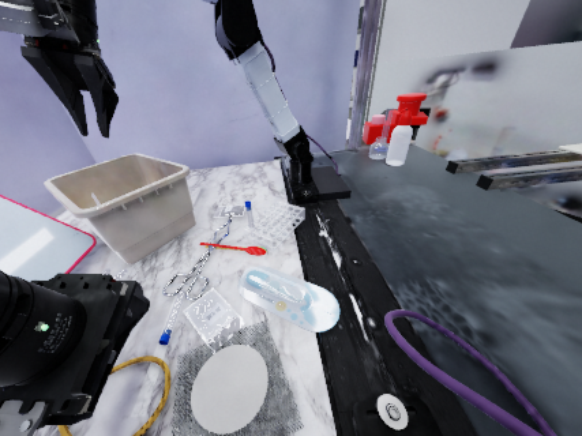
Work out how far the surface at (533, 279) is from the camera's viewpoint.
~36.4 centimetres
What's the camera-distance offset of the wash bottle at (402, 135) beyond the clear test tube rack at (265, 240)?
~27.2 centimetres
depth from camera for the yellow rubber tube at (147, 359)
~25.3 centimetres
